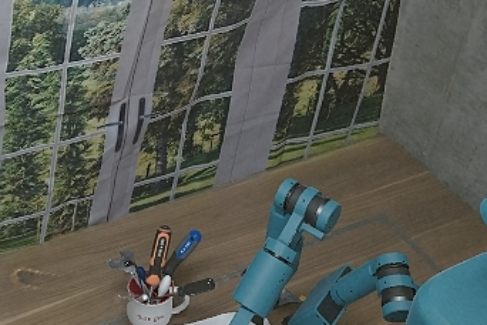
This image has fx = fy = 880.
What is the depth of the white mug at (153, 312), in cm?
190.1
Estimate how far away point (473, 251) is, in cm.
205.4
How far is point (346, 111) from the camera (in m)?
2.269
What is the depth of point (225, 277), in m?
1.938
